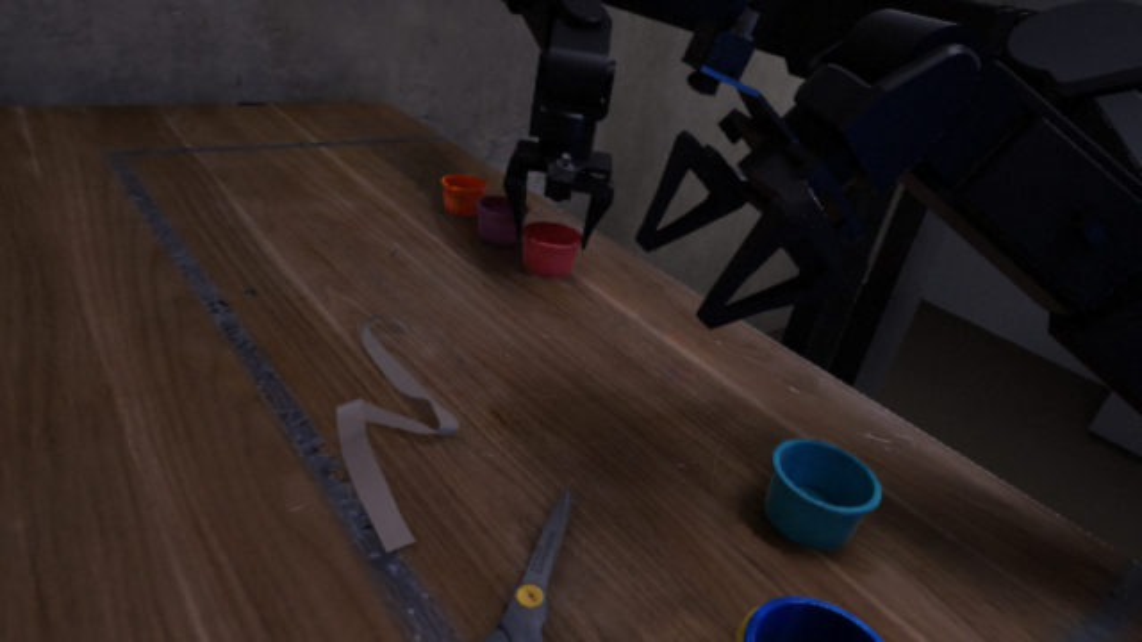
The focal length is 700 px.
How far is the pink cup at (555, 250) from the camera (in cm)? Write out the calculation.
True size ≈ 6.0 cm
Edges: (522, 240), (574, 257)
Size in the image = sqrt((574 - 522)^2 + (257 - 240)^2) = 55 px
Depth = focal length * true size / size in the image = 700 * 6.0 / 55 = 76.4 cm
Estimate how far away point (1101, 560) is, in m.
0.514
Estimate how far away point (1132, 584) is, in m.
0.497
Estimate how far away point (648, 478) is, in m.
0.514
